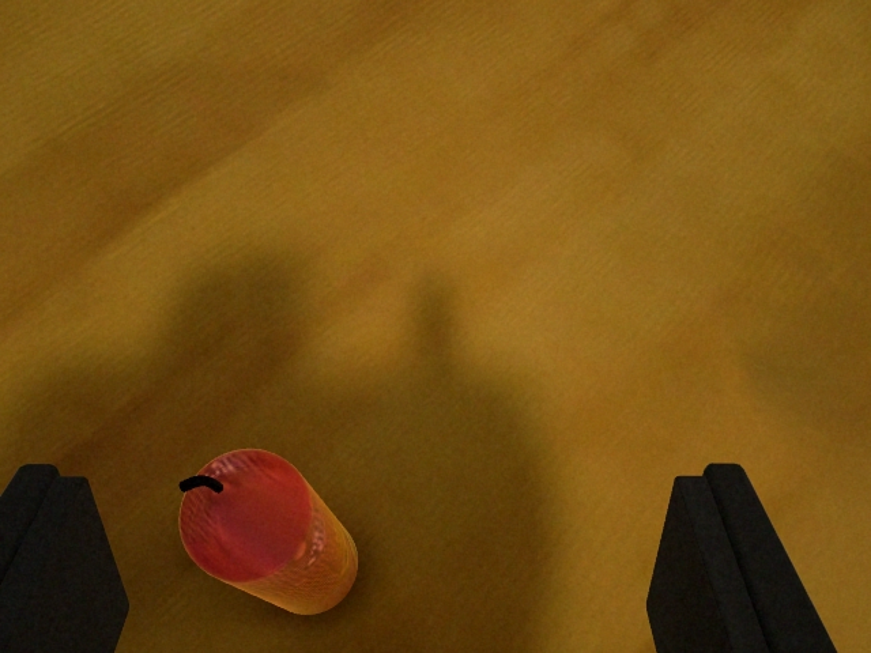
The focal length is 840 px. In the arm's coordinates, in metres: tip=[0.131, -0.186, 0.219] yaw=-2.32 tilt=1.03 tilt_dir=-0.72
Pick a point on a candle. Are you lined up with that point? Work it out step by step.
Candle: pixel (259, 525)
Spot straight below the gripper: (445, 627)
Offset right in the image ~ -0.031 m
Offset up in the image ~ 0.014 m
Image right, in the arm's axes = (cos(yaw), sin(yaw)) = (cos(-2.32), sin(-2.32)) = (-0.681, -0.732)
Image up, in the arm's axes = (-sin(yaw), cos(yaw)) = (0.732, -0.681)
Move = offset right * image right + offset up * image up = -0.031 * (-0.681, -0.732) + 0.014 * (0.732, -0.681) = (0.031, 0.013) m
New position = tip + move = (0.131, -0.186) + (0.031, 0.013) = (0.162, -0.173) m
Length of the move = sqrt(0.031**2 + 0.013**2) = 0.034 m
Lined up (within 0.02 m)? 0.034 >= 0.02, so no
